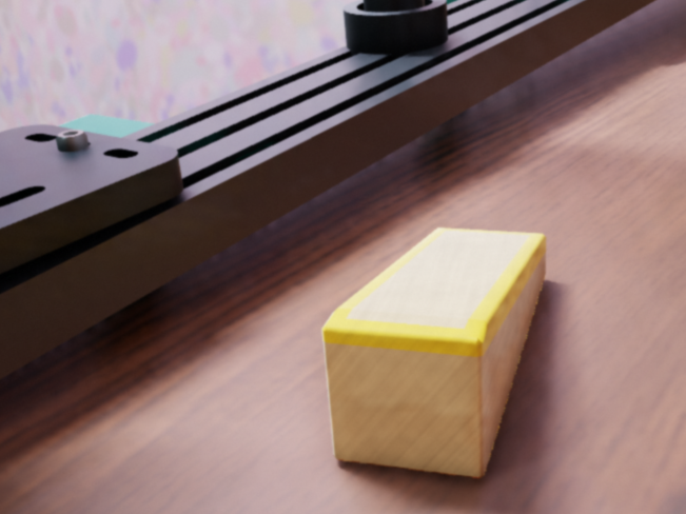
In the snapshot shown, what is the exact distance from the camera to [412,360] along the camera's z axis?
0.601 feet

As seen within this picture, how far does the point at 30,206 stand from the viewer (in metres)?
0.23

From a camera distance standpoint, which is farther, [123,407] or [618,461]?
[123,407]

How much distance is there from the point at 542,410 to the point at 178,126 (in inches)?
6.61

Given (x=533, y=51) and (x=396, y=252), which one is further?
(x=533, y=51)

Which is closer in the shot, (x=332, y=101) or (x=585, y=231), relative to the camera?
(x=585, y=231)

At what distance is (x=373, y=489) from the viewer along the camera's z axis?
0.627 ft

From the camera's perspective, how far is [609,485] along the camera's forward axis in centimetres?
18.7

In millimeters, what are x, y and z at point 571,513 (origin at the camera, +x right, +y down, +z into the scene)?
(43, 48, 180)

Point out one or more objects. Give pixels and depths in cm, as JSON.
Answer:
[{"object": "yellow-edged wooden block", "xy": [464, 328], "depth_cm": 18.2}]

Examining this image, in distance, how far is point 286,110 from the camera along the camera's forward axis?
0.33 metres

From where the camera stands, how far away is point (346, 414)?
0.19 m

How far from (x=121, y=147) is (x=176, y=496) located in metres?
0.11

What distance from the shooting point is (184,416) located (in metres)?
0.22

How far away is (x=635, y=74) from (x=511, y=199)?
17.7 cm

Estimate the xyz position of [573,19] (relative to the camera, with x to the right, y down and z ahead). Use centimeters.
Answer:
(10.4, -10.7, 43.6)

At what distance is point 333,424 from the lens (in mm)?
195

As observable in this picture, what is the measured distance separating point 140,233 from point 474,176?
0.481ft
